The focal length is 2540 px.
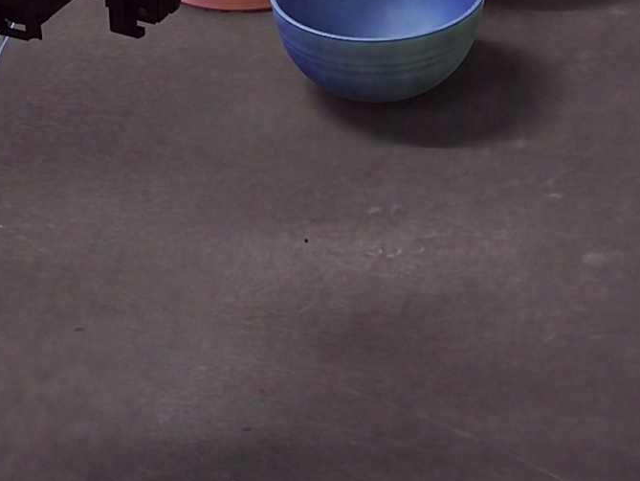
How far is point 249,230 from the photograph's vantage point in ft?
5.302

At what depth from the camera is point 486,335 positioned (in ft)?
4.959

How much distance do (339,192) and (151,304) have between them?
167 mm

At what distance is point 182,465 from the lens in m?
1.421

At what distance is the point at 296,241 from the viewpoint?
1.603m

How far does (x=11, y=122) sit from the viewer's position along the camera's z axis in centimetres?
174.0

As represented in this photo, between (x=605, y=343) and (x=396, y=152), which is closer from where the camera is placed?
(x=605, y=343)

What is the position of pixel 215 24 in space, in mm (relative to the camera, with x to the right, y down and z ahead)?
(-76, -157, 1843)

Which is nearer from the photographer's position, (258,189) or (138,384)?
(138,384)

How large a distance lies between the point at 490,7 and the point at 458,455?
521 millimetres

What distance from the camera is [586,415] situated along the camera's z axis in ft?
4.736

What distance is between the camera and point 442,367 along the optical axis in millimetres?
1487

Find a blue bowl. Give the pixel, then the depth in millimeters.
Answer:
(428,1), 1790 millimeters

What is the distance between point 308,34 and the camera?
5.525ft

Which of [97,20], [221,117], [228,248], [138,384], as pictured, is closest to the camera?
[138,384]

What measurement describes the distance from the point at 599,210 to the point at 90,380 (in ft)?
1.161

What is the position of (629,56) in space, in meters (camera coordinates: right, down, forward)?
(0.218, -0.129, 1.782)

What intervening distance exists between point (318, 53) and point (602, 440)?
1.279ft
